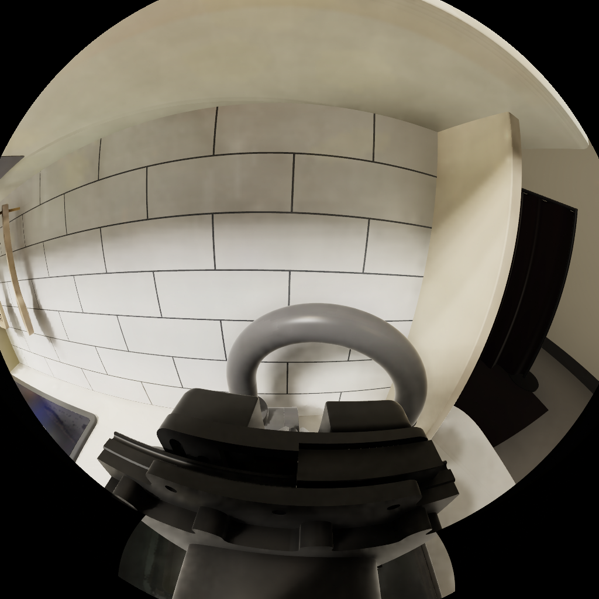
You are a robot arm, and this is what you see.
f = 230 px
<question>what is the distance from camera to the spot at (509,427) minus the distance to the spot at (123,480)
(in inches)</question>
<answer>The spot at (509,427) is 22.6 inches farther back.</answer>
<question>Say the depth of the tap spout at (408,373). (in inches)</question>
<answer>3.9 inches, roughly.</answer>
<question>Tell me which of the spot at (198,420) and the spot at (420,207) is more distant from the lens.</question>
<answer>The spot at (420,207) sits farther back.</answer>
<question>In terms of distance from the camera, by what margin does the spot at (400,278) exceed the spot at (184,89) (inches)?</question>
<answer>It's 3.2 inches deeper.</answer>
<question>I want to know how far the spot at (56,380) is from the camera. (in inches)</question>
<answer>It's roughly 6.9 inches from the lens.</answer>
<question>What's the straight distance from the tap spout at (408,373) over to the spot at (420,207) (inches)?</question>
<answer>About 4.2 inches.</answer>
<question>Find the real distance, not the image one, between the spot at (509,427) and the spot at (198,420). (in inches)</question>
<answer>The distance is about 49.2 inches.</answer>
